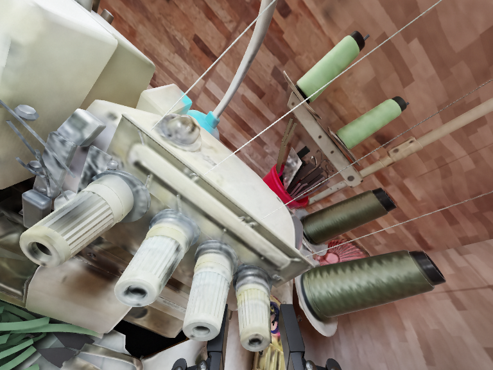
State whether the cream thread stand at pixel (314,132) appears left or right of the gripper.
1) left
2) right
2
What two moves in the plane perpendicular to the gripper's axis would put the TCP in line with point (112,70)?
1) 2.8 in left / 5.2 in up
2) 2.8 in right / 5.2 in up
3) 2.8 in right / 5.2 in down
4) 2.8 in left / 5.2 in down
1
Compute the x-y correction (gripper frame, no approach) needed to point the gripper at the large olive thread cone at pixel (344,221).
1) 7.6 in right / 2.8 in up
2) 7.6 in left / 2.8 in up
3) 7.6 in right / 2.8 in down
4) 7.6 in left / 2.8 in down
3
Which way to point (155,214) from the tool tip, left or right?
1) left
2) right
1
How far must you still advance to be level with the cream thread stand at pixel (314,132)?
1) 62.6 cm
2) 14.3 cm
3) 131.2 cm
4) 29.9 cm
4
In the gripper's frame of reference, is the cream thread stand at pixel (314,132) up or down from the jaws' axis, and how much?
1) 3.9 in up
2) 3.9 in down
1
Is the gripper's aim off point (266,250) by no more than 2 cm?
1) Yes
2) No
2
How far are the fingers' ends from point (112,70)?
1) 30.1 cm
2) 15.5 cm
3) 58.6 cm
2
